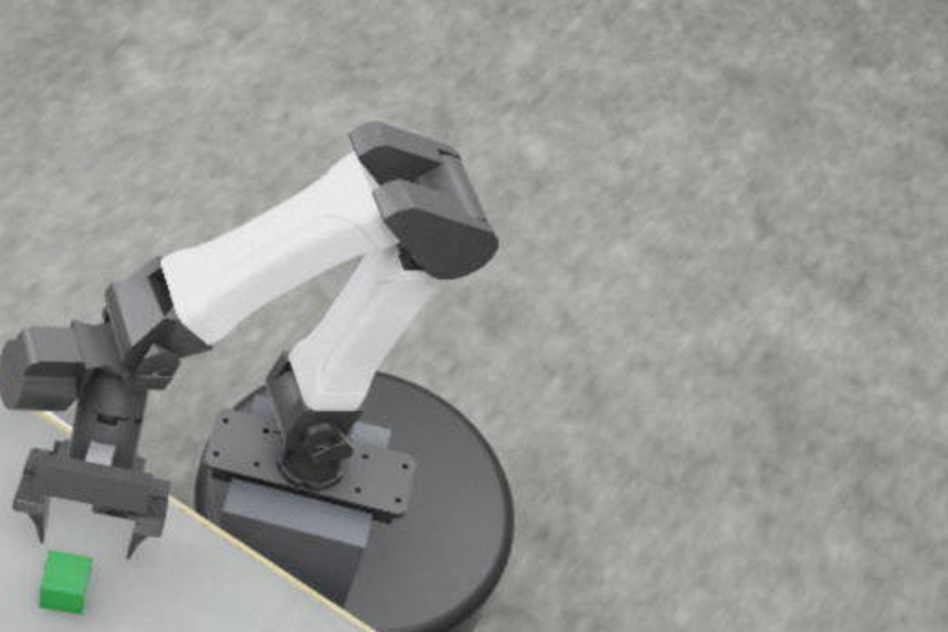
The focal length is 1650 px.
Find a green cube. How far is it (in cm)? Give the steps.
Location: (61, 574)
Edge pixels: (60, 610), (70, 553)
Size in pixels = sqrt((70 - 60)^2 + (610 - 553)^2) = 58 px
True size ≈ 5.2 cm
Depth = focal length * true size / size in pixels = 1650 * 5.2 / 58 = 147.9 cm
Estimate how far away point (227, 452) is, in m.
1.587
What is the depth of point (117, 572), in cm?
151.3
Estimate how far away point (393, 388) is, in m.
2.374
